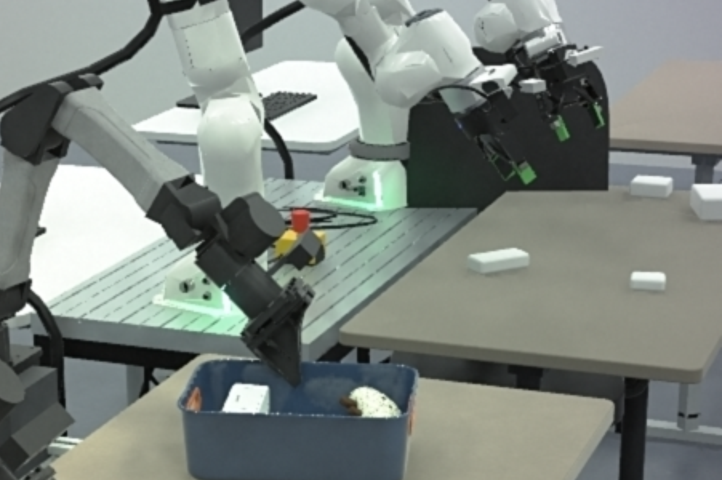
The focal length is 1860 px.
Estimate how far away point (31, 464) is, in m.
2.62
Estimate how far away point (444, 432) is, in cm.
237.5
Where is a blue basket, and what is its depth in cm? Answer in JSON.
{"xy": [231, 448], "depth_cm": 220.4}
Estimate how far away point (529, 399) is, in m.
2.49
